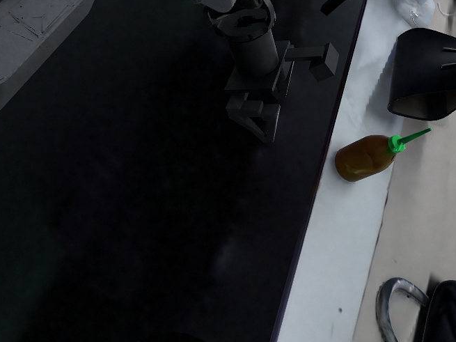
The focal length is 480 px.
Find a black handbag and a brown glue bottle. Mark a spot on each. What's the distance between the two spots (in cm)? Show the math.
Black handbag: at (425, 92), depth ≈ 81.6 cm
Brown glue bottle: at (351, 157), depth ≈ 76.7 cm
Difference across the image ≈ 17.5 cm
Depth difference = 81.6 - 76.7 = 4.9 cm
Distance = √(difference across the image² + depth difference²) = √(17.5² + 4.9²) = 18.2 cm
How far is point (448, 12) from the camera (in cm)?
118.6
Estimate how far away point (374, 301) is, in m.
0.75
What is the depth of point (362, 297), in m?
0.74
